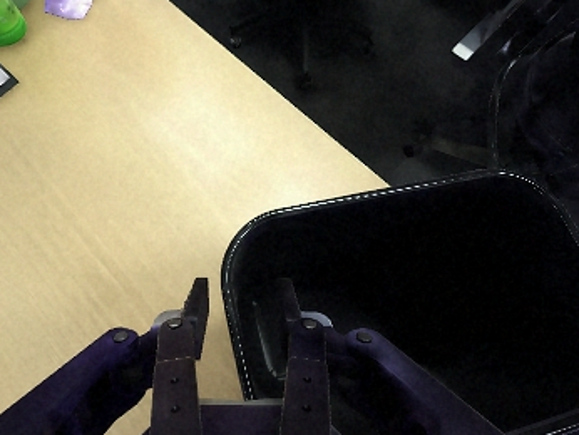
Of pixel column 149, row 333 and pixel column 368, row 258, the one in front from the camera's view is pixel column 149, row 333.
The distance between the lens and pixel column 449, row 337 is 27 cm.
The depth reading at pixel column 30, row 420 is 6 cm.
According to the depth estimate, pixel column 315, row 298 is 30 cm from the camera.
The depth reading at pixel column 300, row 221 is 17 cm.
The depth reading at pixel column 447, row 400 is 9 cm.
